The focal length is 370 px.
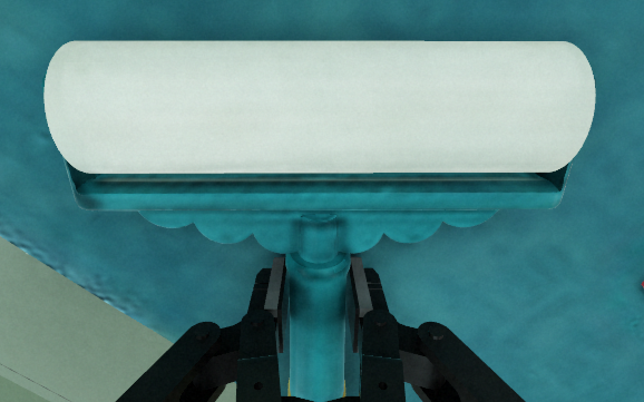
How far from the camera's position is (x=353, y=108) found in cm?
10.5

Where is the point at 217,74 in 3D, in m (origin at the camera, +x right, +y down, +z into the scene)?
(-0.030, -0.037, 0.104)

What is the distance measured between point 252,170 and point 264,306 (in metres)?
0.05

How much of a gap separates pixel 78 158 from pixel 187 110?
0.04 metres

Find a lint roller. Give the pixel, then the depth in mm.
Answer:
[164,128], 106 mm

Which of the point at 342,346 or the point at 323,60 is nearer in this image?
the point at 323,60

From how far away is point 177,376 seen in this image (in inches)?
4.52

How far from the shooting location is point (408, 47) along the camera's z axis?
0.365 feet

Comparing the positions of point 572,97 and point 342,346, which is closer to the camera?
point 572,97

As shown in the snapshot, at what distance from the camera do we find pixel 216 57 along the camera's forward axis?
0.11 meters

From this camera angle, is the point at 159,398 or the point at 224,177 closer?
the point at 159,398

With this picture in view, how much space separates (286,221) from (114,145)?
65 millimetres

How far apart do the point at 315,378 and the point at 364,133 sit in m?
0.12

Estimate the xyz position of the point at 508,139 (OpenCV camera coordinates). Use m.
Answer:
(0.055, -0.018, 0.111)

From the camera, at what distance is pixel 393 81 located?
10.5 cm

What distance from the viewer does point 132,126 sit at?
4.14 inches

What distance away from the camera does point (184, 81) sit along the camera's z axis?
103 millimetres

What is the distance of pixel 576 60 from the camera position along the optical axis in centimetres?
10.9
